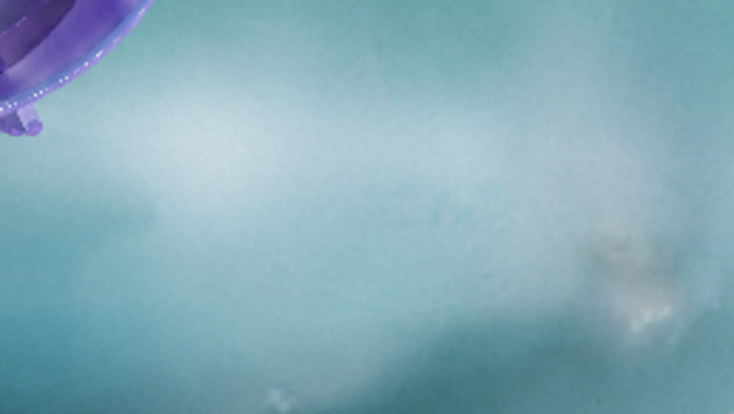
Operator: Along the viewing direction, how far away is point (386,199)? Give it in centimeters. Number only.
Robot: 52.4
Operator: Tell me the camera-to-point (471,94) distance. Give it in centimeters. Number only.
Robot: 54.3
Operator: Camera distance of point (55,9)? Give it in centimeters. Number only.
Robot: 23.3
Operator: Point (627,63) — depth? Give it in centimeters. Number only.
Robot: 60.1
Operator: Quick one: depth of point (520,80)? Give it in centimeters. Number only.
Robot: 55.9
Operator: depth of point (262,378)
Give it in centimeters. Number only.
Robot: 50.1
